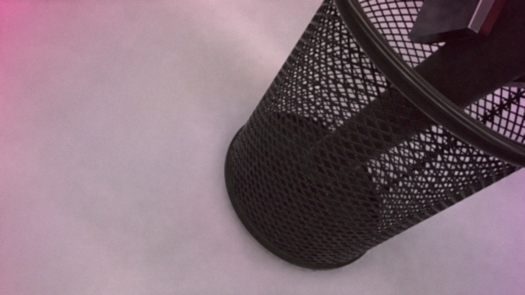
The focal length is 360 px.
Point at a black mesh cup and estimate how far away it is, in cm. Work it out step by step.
Position in the image: (330, 213)
Edge pixels: (280, 68), (442, 210)
Size in pixels = sqrt((442 - 280)^2 + (210 - 68)^2) = 215 px
Actual size ≈ 6.9 cm
Distance = focal length * actual size / size in pixels = 360 * 6.9 / 215 = 11.6 cm
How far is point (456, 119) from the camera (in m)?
0.08
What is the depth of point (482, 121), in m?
0.14
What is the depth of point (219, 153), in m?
0.17
